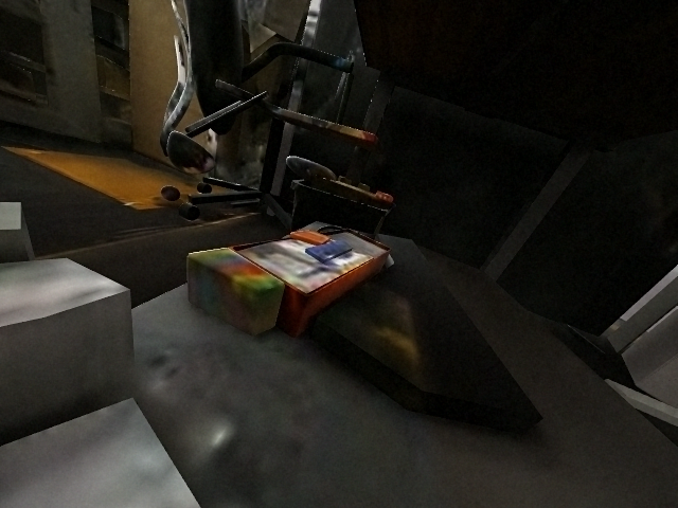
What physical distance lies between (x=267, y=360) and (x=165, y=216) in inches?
29.73

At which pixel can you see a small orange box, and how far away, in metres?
(311, 237), 0.325 metres

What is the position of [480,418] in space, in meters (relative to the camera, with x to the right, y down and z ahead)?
(0.139, 0.161, 0.199)

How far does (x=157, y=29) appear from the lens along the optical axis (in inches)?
39.50

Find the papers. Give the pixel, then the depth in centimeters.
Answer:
(285,259), 25.0 centimeters

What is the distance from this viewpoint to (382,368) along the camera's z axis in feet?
0.641

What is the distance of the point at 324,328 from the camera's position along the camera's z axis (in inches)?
8.56

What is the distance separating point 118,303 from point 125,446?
0.182 ft

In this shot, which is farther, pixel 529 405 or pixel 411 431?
pixel 529 405

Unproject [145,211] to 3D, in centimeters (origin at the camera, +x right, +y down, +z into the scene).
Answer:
(-64.2, -14.2, 67.6)

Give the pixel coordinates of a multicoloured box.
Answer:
[233, 298]

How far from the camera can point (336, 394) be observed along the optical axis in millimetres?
184

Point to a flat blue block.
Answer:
(329,249)

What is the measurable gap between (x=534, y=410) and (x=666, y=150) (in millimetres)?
1222

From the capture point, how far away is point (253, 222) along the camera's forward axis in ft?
2.958

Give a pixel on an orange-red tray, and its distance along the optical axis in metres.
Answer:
[297,301], 0.203 metres

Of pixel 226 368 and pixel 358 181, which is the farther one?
pixel 358 181

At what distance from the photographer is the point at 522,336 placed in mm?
424

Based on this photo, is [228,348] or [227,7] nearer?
[228,348]

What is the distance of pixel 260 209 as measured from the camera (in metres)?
1.106

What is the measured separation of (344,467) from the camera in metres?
0.141

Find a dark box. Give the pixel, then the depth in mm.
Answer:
(404, 315), 282 mm

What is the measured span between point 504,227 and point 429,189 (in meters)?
0.361
